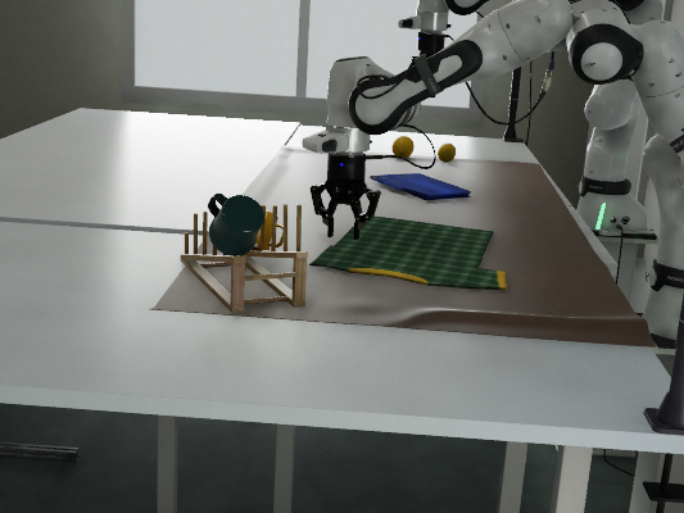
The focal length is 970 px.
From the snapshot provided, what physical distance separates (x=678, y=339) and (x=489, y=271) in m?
0.650

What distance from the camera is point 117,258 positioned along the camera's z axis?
178.1cm

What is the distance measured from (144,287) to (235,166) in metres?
1.067

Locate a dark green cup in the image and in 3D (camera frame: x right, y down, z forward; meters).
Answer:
(235,216), at (-0.160, -0.061, 1.460)

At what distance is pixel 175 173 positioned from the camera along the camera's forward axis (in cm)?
250.2

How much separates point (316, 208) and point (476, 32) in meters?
0.476

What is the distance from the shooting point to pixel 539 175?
282.7 cm

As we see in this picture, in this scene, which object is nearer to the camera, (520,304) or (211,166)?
(520,304)

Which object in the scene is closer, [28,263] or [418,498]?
[28,263]

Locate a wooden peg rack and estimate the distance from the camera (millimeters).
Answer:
(236, 275), 1508 millimeters

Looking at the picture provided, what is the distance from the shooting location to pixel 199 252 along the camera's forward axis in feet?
6.044

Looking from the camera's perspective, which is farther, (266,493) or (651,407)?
(266,493)

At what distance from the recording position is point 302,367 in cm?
133.3

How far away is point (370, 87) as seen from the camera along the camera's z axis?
1.729 m

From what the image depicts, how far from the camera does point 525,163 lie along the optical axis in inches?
118.18

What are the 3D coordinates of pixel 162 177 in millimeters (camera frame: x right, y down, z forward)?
(-451, -198, 2447)

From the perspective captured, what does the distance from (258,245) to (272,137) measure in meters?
1.471

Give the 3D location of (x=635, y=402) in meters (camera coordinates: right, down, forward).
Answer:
(0.390, 0.193, 1.282)

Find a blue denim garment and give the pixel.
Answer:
[420, 189]

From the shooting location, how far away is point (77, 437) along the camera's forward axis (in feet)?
8.803
